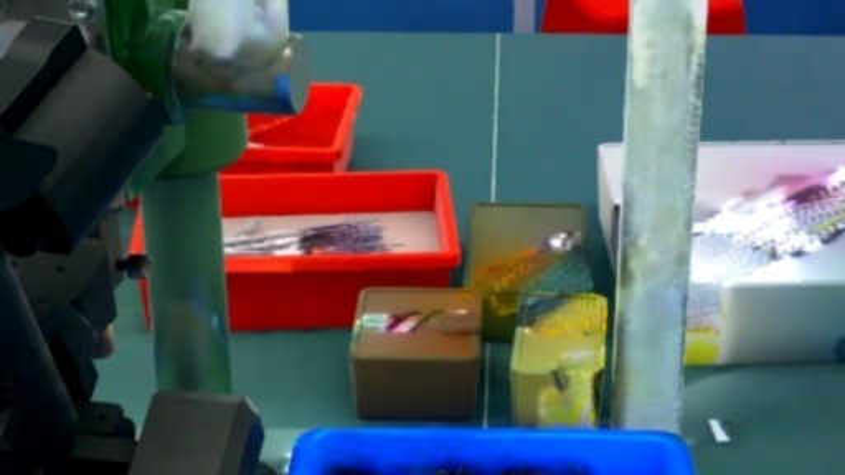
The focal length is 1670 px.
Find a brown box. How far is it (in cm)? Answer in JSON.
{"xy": [426, 370], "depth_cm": 96.7}
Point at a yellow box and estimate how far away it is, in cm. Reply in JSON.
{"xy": [560, 335], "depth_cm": 97.2}
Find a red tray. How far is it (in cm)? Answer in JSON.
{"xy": [286, 277], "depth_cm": 106.8}
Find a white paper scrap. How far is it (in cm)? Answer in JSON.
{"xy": [725, 427], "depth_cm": 97.6}
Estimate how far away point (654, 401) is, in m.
0.941
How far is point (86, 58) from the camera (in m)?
0.588
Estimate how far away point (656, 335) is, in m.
0.923
